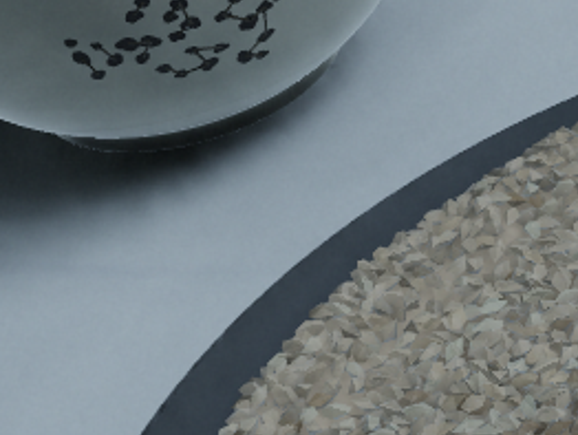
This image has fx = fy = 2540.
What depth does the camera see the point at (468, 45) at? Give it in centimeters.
46.8 centimetres.
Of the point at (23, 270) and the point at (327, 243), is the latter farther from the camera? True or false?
False.
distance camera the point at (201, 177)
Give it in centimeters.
45.2 centimetres.
